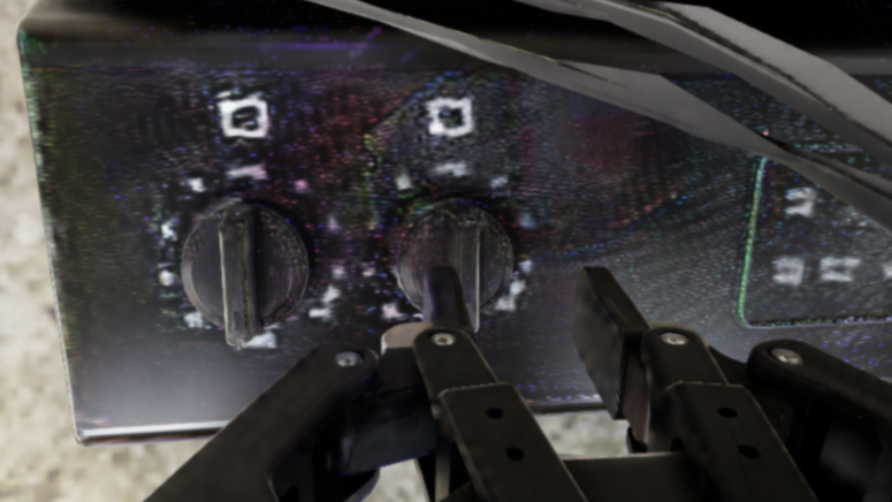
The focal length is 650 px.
From this vantage point, how far off is the burner knob located at (267, 258), in cm? Answer: about 21.8 centimeters
check: width of the burner knob located at (267, 258) < 2.6 centimeters? Return a boolean. Answer: false
